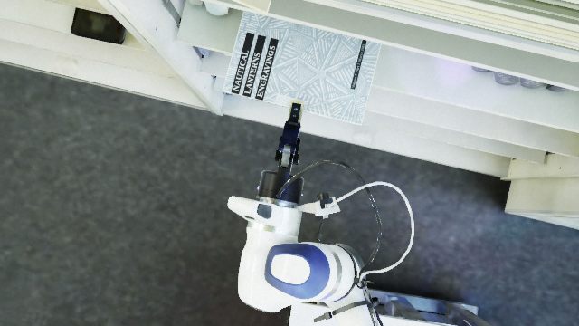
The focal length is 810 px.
Say the depth of pixel (506, 177).
a. 77cm
b. 143cm
c. 41cm
d. 266cm
Answer:
d
What's the camera depth reading for pixel (427, 180)?
a. 744cm
b. 451cm
c. 166cm
d. 274cm
Answer:
d
From the camera, how far is pixel (32, 185)?
a. 274cm
b. 480cm
c. 843cm
d. 156cm
Answer:
a
Distance from camera to pixel (43, 114): does it exceed 200cm?
a. Yes
b. No
Answer:
a
Given 500cm, is pixel (550, 319) nearer the camera than that?
a. Yes
b. No
Answer:
a
